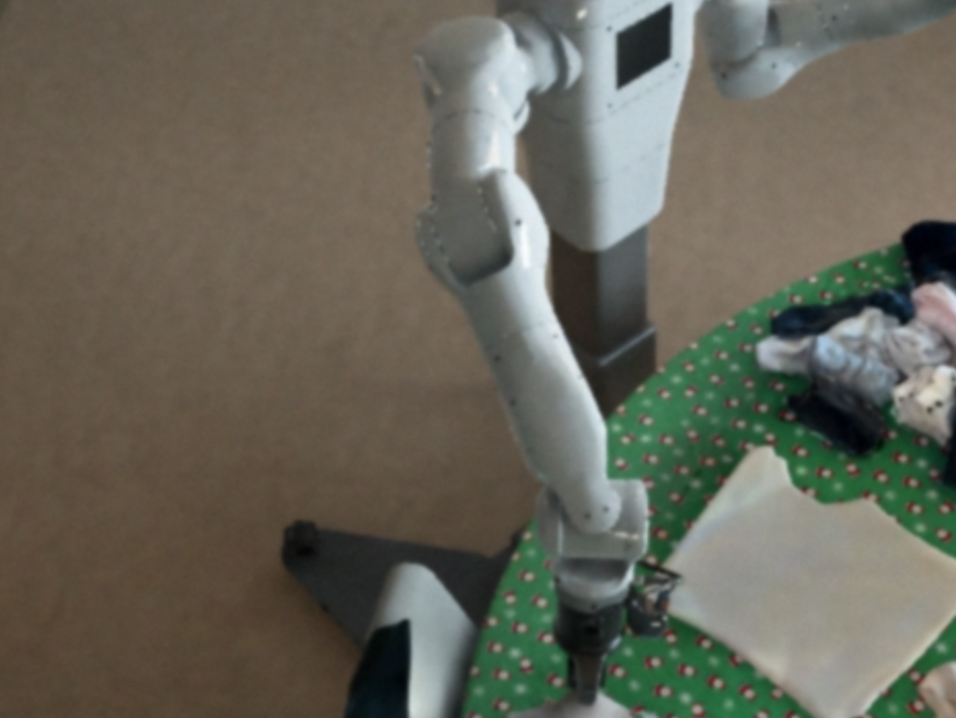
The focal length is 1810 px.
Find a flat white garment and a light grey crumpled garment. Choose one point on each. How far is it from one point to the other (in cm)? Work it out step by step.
Flat white garment: pixel (817, 601), depth: about 205.1 cm
Light grey crumpled garment: pixel (839, 363), depth: about 223.8 cm
Gap in the image plane: about 28.1 cm
Depth gap = 223.8 - 205.1 = 18.7 cm
Distance = sqrt(gap in the image plane^2 + depth gap^2) = sqrt(28.1^2 + 18.7^2) = 33.8 cm
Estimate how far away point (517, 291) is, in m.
1.773
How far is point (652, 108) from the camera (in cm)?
219.1
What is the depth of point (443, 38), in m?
2.024
